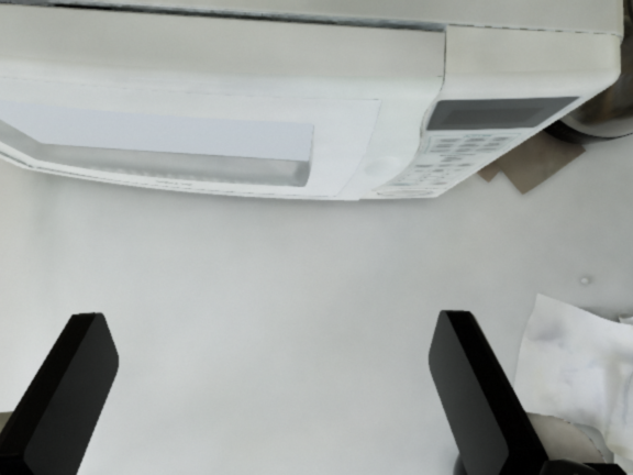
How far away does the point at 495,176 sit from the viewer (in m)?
0.555

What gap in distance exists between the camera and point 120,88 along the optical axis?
0.239 m

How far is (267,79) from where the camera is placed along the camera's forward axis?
0.229 metres

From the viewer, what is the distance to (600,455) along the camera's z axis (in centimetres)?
8.0

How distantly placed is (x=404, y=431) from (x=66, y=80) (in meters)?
0.491

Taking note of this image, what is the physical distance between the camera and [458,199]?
1.796 ft

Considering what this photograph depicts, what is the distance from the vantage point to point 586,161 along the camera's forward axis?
1.852 ft

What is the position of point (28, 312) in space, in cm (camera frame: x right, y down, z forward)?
(-36.1, 9.4, 49.4)

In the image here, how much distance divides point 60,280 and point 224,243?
0.211m

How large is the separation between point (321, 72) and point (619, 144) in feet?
1.694

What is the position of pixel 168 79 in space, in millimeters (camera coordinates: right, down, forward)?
(-83, -88, 228)

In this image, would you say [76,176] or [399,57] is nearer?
[399,57]

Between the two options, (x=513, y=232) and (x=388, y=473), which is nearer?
(x=388, y=473)

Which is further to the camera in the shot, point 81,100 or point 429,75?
point 81,100

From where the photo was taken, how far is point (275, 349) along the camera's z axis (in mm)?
508

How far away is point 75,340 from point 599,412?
57.4 cm

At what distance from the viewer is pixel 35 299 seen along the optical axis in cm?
49.7
